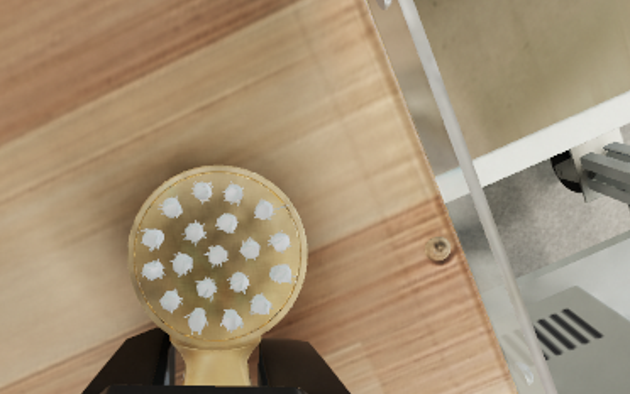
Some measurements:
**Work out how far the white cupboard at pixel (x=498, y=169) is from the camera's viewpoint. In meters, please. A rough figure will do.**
0.24

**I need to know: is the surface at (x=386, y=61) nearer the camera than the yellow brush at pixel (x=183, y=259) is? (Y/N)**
N.

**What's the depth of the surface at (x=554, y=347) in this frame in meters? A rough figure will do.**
0.49

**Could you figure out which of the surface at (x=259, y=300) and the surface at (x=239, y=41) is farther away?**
surface at (x=239, y=41)

